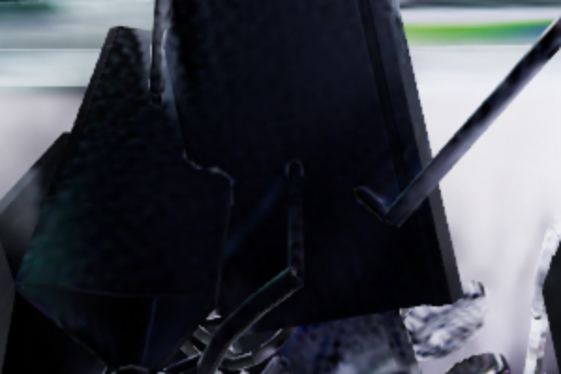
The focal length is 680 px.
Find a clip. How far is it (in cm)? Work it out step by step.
Location: (222, 160)
Endpoints: (90, 78), (451, 242)
Size in the image = sqrt((451 - 90)^2 + (242 - 78)^2) = 397 px
Real size ≈ 5.9 cm
Depth = focal length * real size / size in the image = 680 * 5.9 / 397 = 10.1 cm
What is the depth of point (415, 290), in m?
0.088
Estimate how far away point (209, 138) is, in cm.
9.4
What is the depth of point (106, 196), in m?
0.091
